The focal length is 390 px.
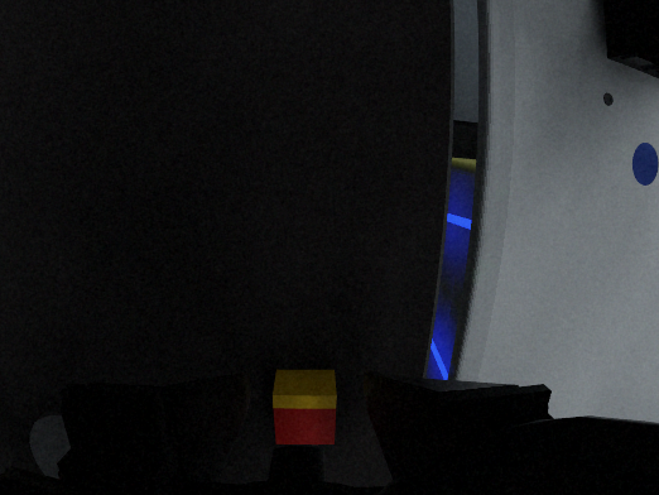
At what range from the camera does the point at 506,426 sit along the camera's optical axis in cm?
7.5

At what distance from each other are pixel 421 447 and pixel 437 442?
11mm

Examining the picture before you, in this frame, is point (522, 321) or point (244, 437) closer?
point (522, 321)

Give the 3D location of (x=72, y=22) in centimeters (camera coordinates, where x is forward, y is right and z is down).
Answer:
(12.0, -10.5, -9.9)

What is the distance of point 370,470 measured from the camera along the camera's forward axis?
185 millimetres

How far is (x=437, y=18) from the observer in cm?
12.8

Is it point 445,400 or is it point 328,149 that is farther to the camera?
point 328,149

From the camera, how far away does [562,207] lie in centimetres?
13.7

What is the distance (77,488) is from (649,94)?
0.25 m

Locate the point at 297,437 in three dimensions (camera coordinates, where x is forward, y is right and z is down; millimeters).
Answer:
(152, -14, 81)

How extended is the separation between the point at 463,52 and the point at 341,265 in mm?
873

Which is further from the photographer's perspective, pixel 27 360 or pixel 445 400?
pixel 27 360

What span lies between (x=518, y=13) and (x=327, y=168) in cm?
9.6

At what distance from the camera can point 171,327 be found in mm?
158

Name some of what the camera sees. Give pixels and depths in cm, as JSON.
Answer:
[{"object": "red yellow block", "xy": [304, 424], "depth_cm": 15.0}]

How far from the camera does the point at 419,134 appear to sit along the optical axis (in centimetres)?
14.1

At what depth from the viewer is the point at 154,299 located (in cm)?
15.4

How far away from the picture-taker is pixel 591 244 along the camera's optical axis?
5.58 inches
